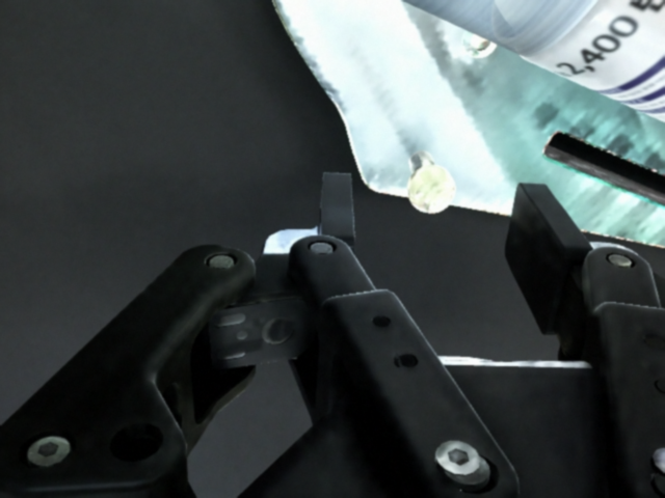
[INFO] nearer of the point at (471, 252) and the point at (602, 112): the point at (602, 112)
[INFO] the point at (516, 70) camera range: 7.9 inches
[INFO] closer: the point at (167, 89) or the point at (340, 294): the point at (340, 294)
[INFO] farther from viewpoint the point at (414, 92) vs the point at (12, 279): the point at (12, 279)
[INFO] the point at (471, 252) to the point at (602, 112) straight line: 2.8 inches
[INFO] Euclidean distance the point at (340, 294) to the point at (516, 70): 4.8 inches
